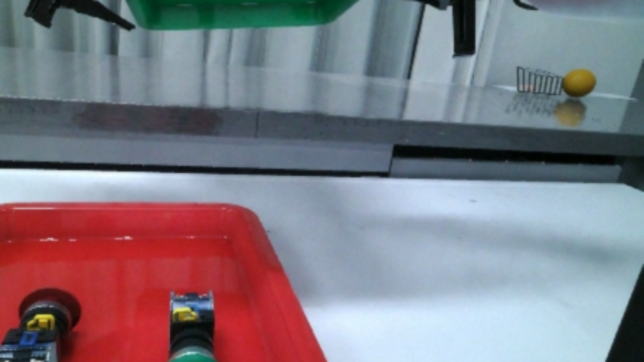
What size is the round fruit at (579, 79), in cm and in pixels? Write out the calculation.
Real size ≈ 7.4 cm
Edge pixels: (579, 69), (579, 98)
Size in the image = 98 - 69 = 29 px
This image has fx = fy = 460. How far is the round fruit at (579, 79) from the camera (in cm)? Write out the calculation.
Depth = focal length · real size / size in the image = 460 · 7.4 / 29 = 117.4 cm
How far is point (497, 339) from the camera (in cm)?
35.9
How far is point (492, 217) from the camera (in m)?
0.603
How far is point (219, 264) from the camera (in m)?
0.420
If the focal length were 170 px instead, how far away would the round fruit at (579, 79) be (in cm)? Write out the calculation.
Depth = focal length · real size / size in the image = 170 · 7.4 / 29 = 43.4 cm
